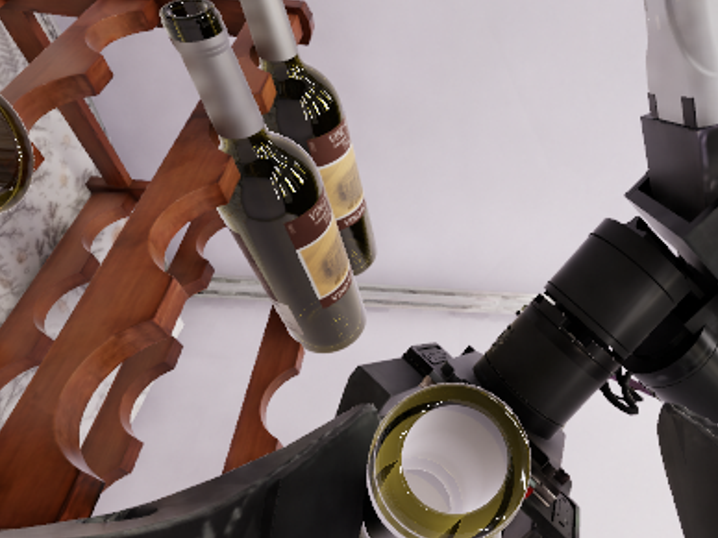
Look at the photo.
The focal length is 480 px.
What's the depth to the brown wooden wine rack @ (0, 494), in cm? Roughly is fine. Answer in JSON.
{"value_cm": 21}

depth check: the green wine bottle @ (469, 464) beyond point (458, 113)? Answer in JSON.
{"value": false}

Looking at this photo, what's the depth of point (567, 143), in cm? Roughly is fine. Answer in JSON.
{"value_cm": 62}

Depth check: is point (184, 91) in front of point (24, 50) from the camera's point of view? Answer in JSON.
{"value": false}

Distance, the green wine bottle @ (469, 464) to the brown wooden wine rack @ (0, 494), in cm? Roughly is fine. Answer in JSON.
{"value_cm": 18}

